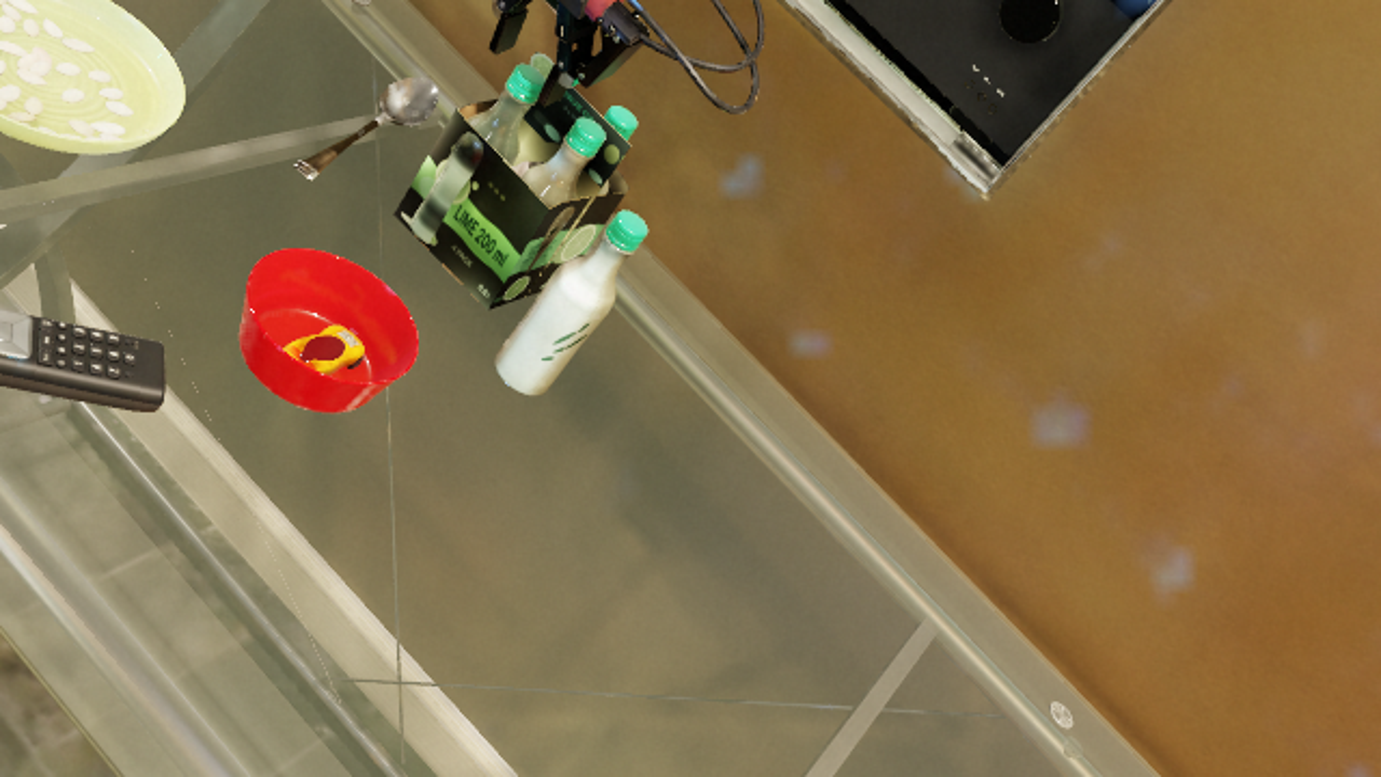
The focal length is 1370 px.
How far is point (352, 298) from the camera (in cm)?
95.1
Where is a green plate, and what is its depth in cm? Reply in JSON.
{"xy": [111, 29], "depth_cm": 102.7}
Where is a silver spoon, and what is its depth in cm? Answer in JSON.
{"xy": [419, 93], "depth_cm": 119.9}
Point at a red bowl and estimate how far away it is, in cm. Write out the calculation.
Location: (296, 283)
Opposite edges: (246, 295), (403, 373)
Size in pixels = sqrt((403 - 246)**2 + (373 - 295)**2) = 175 px
Real size ~ 11.3 cm
Depth = focal length * real size / size in pixels = 1370 * 11.3 / 175 = 88.5 cm
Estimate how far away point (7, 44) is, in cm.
95.2
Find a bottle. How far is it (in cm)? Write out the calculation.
Location: (562, 173)
Opposite edges: (537, 196), (582, 155)
Size in pixels = sqrt((582 - 537)**2 + (196 - 155)**2) = 61 px
Real size ~ 4.6 cm
Depth = focal length * real size / size in pixels = 1370 * 4.6 / 61 = 103.3 cm
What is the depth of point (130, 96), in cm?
99.4
